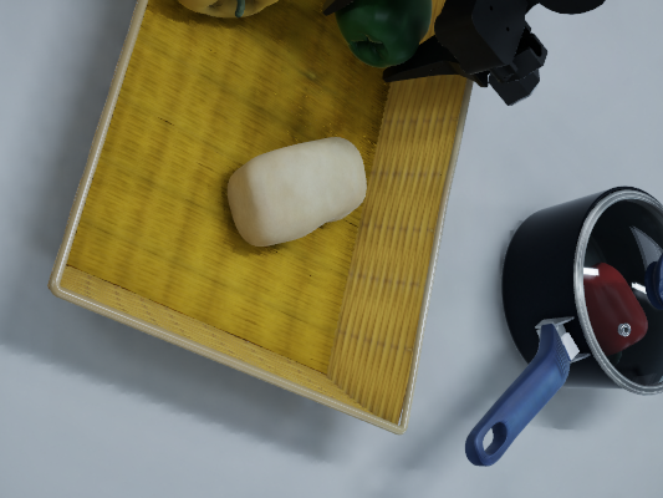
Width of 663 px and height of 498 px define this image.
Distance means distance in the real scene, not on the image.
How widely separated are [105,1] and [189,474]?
0.319 meters

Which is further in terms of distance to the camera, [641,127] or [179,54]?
[641,127]

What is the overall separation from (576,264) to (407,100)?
0.185 meters

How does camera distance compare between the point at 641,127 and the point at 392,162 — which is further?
the point at 641,127

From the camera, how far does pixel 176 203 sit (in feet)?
2.503

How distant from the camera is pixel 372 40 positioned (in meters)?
0.808

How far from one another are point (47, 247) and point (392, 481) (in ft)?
1.062

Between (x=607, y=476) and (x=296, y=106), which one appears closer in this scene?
(x=296, y=106)

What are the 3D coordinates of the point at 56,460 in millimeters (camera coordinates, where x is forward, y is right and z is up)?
(691, -167, -128)

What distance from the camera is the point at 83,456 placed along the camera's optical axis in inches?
27.67

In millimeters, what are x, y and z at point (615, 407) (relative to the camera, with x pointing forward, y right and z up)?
(1046, 260, -145)

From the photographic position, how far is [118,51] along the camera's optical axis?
2.490ft

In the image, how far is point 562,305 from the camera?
0.905 m

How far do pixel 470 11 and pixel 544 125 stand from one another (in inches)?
13.47

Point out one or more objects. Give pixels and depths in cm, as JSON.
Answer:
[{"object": "clear glass pot lid", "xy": [651, 262], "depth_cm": 93.4}, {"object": "bread", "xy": [296, 204], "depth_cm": 77.7}, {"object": "black saucepan", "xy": [550, 289], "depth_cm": 91.5}]

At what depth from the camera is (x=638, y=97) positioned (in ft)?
3.733

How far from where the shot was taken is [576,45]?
3.557ft

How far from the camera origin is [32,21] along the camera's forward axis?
72.1cm
